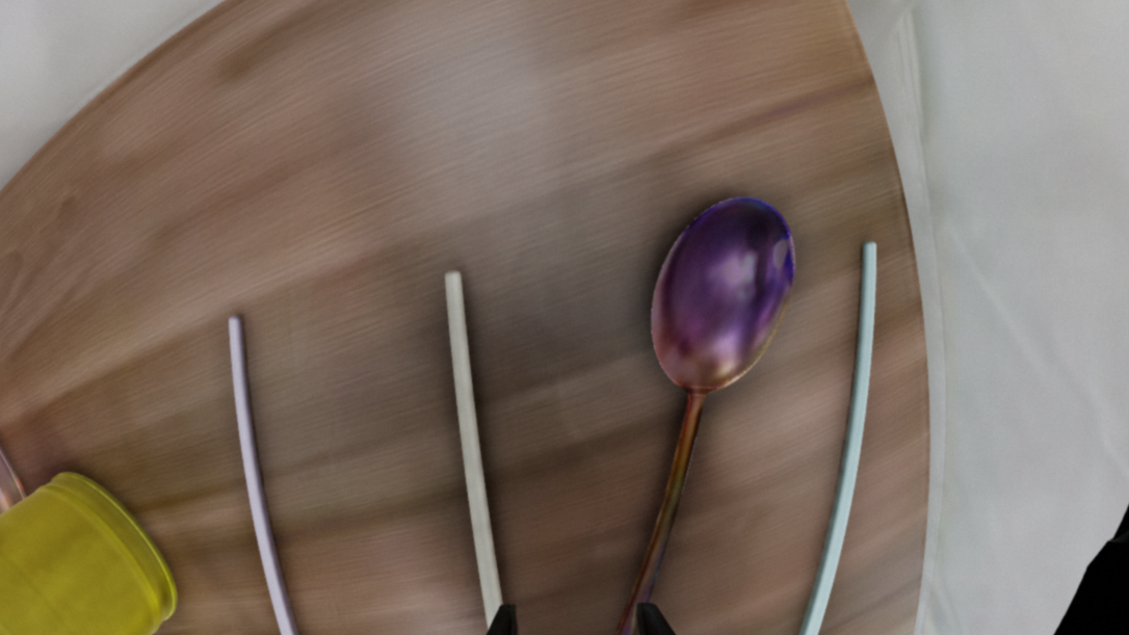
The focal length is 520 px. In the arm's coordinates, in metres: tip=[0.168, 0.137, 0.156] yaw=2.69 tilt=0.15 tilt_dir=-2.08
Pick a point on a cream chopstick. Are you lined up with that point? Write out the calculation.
Cream chopstick: at (492, 592)
Where the gripper would land: (562, 476)
Offset right in the picture: about -0.023 m
Offset up in the picture: about -0.046 m
Picture right, in the arm's axes = (cos(yaw), sin(yaw)) = (cos(2.69), sin(2.69)) = (-0.900, 0.436)
Picture up, in the arm's axes = (-sin(yaw), cos(yaw)) = (-0.436, -0.900)
Move = offset right * picture right + offset up * picture up = -0.023 * (-0.900, 0.436) + (-0.046) * (-0.436, -0.900) = (0.041, 0.031) m
Goal = tip + move = (0.168, 0.137) + (0.041, 0.031) = (0.209, 0.168) m
Length of the move = sqrt(0.041^2 + 0.031^2) = 0.051 m
Lined up (within 0.02 m)? 0.051 >= 0.02, so no
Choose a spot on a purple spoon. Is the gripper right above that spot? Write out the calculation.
Purple spoon: at (719, 327)
Where the gripper would land: (562, 476)
Offset right in the picture: about 0.046 m
Offset up in the picture: about 0.048 m
Picture right, in the arm's axes = (cos(yaw), sin(yaw)) = (cos(2.69), sin(2.69)) = (-0.900, 0.436)
Picture up, in the arm's axes = (-sin(yaw), cos(yaw)) = (-0.436, -0.900)
Move = offset right * picture right + offset up * picture up = 0.046 * (-0.900, 0.436) + 0.048 * (-0.436, -0.900) = (-0.062, -0.023) m
Goal = tip + move = (0.168, 0.137) + (-0.062, -0.023) = (0.106, 0.114) m
Length of the move = sqrt((-0.062)^2 + (-0.023)^2) = 0.066 m
Lined up (within 0.02 m)? 0.066 >= 0.02, so no
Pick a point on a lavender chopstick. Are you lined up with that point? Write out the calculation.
Lavender chopstick: at (246, 432)
Where the gripper would land: (562, 476)
Offset right in the picture: about -0.103 m
Offset up in the picture: about 0.012 m
Picture right, in the arm's axes = (cos(yaw), sin(yaw)) = (cos(2.69), sin(2.69)) = (-0.900, 0.436)
Picture up, in the arm's axes = (-sin(yaw), cos(yaw)) = (-0.436, -0.900)
Move = offset right * picture right + offset up * picture up = -0.103 * (-0.900, 0.436) + 0.012 * (-0.436, -0.900) = (0.087, -0.056) m
Goal = tip + move = (0.168, 0.137) + (0.087, -0.056) = (0.255, 0.081) m
Length of the move = sqrt(0.087^2 + (-0.056)^2) = 0.103 m
Lined up (within 0.02 m)? 0.103 >= 0.02, so no
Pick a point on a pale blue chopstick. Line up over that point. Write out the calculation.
Pale blue chopstick: at (822, 597)
Where the gripper would land: (562, 476)
Offset right in the picture: about 0.106 m
Offset up in the picture: about -0.064 m
Picture right, in the arm's axes = (cos(yaw), sin(yaw)) = (cos(2.69), sin(2.69)) = (-0.900, 0.436)
Picture up, in the arm's axes = (-sin(yaw), cos(yaw)) = (-0.436, -0.900)
Move = offset right * picture right + offset up * picture up = 0.106 * (-0.900, 0.436) + (-0.064) * (-0.436, -0.900) = (-0.067, 0.104) m
Goal = tip + move = (0.168, 0.137) + (-0.067, 0.104) = (0.101, 0.241) m
Length of the move = sqrt((-0.067)^2 + 0.104^2) = 0.124 m
Lined up already (within 0.02 m)? 0.124 >= 0.02, so no
